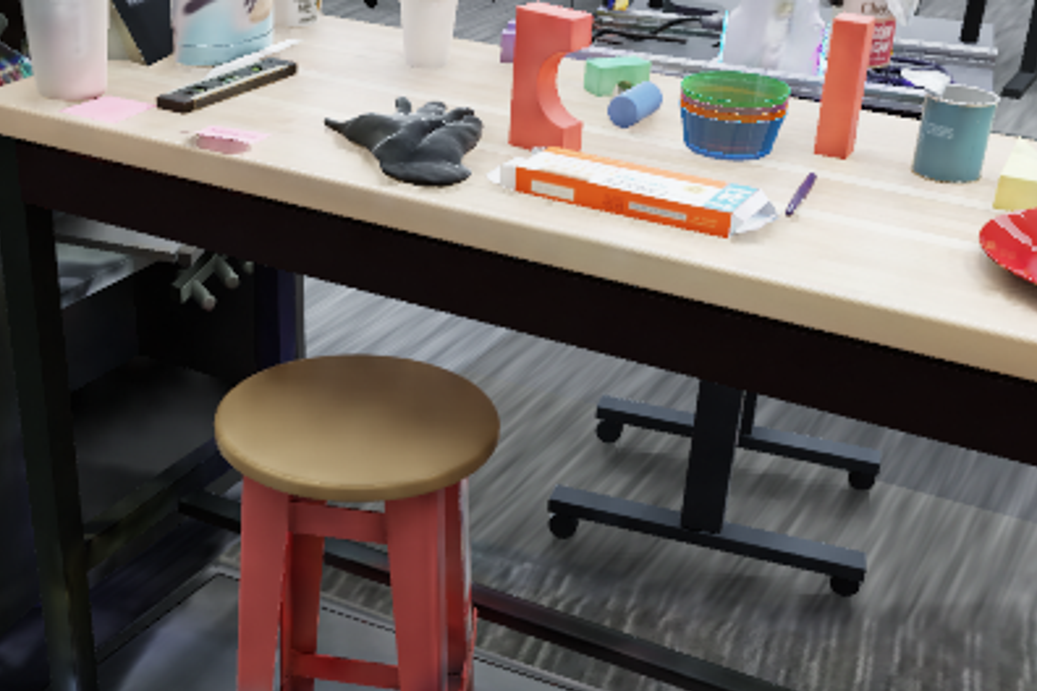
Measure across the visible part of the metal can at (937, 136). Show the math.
Real size: about 11.3 cm
Opposite edges: (927, 180), (951, 83)
Size in the image = sqrt((951 - 927)^2 + (180 - 83)^2) = 100 px
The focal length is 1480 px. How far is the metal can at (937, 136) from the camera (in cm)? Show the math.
Depth = focal length * real size / size in the image = 1480 * 11.3 / 100 = 167.2 cm
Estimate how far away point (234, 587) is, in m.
2.658
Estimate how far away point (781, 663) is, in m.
2.506
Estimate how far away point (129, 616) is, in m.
2.574
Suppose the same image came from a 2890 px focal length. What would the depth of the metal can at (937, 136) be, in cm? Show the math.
Depth = focal length * real size / size in the image = 2890 * 11.3 / 100 = 326.6 cm
